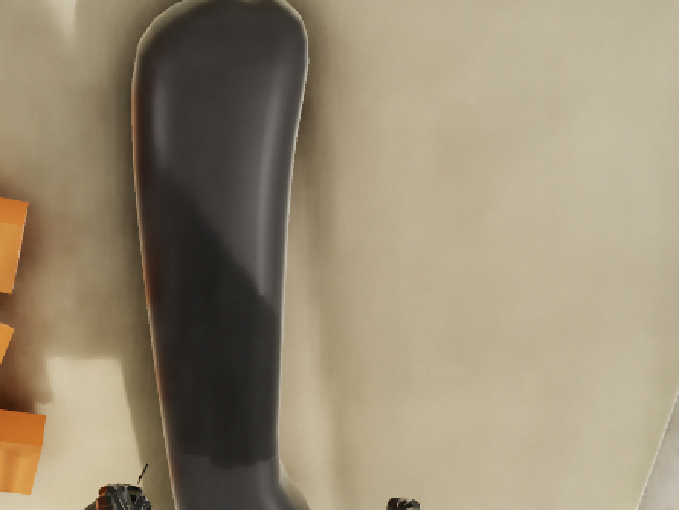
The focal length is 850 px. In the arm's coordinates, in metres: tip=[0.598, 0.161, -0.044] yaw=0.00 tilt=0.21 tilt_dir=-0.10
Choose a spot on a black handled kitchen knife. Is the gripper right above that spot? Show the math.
Black handled kitchen knife: at (226, 150)
Going straight down, the gripper lands at: (249, 463)
Gap right in the picture ≈ -0.005 m
Gap up in the picture ≈ 0.043 m
Picture right, in the arm's axes = (cos(yaw), sin(yaw)) = (cos(0.00), sin(0.00)) = (1.000, 0.000)
Picture up, in the arm's axes = (-sin(yaw), cos(yaw)) = (0.000, 1.000)
Move = gap right × picture right + gap up × picture up = -0.005 × (1.000, 0.000) + 0.043 × (0.000, 1.000) = (-0.005, 0.043) m
Target = tip + move = (0.598, 0.161) + (-0.005, 0.043) = (0.593, 0.204) m
Distance to move = √((-0.005)² + 0.043²) = 0.043 m
Lined up (within 0.02 m)? 0.043 ≥ 0.02, so no
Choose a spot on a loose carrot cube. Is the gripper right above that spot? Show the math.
Loose carrot cube: at (14, 468)
Going straight down, the gripper lands at: (249, 463)
Gap right in the picture ≈ -0.030 m
Gap up in the picture ≈ -0.004 m
Picture right, in the arm's axes = (cos(yaw), sin(yaw)) = (cos(0.00), sin(0.00)) = (1.000, 0.000)
Picture up, in the arm's axes = (-sin(yaw), cos(yaw)) = (0.000, 1.000)
Move = gap right × picture right + gap up × picture up = -0.030 × (1.000, 0.000) + (-0.004) × (0.000, 1.000) = (-0.030, -0.004) m
Target = tip + move = (0.598, 0.161) + (-0.030, -0.004) = (0.568, 0.157) m
Distance to move = √((-0.030)² + (-0.004)²) = 0.030 m
Lined up (within 0.02 m)? 0.030 ≥ 0.02, so no
